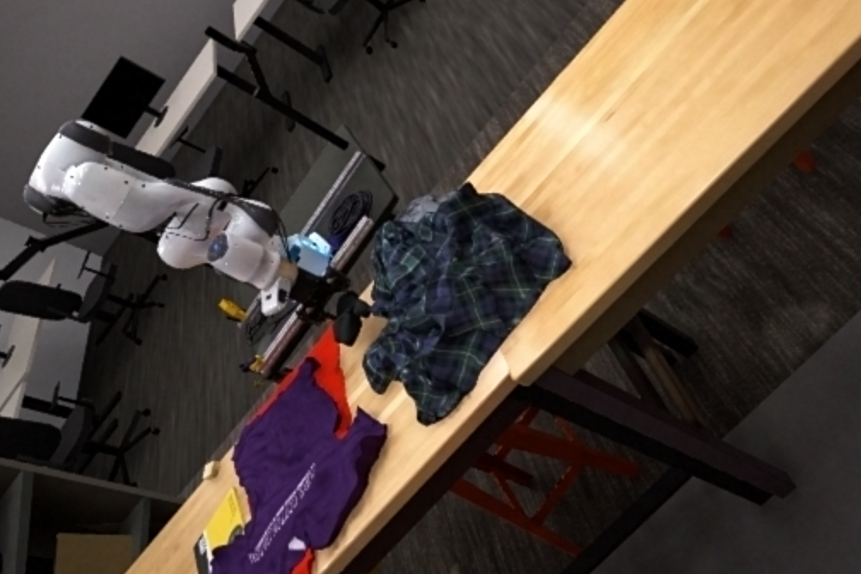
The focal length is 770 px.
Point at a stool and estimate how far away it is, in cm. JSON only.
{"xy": [511, 438], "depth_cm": 212.0}
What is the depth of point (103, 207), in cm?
158.9
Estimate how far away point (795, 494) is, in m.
1.979
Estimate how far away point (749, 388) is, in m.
2.204
